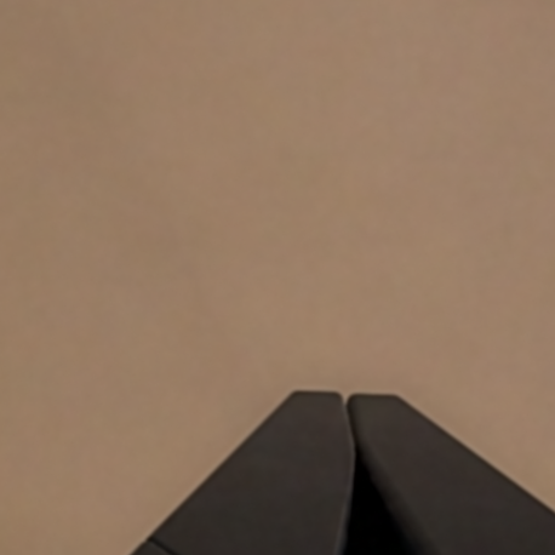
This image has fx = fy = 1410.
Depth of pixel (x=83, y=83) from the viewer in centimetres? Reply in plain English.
Estimated at 16.5 cm.
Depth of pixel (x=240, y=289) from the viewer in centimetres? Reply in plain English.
Estimated at 15.8 cm.
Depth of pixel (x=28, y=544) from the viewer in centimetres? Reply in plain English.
Estimated at 14.8 cm.
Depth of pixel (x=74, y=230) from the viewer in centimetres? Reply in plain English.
Estimated at 15.9 cm.
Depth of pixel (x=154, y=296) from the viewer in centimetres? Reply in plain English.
Estimated at 15.7 cm.
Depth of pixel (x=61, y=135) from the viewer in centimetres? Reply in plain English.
Estimated at 16.3 cm.
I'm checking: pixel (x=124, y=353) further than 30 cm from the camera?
no
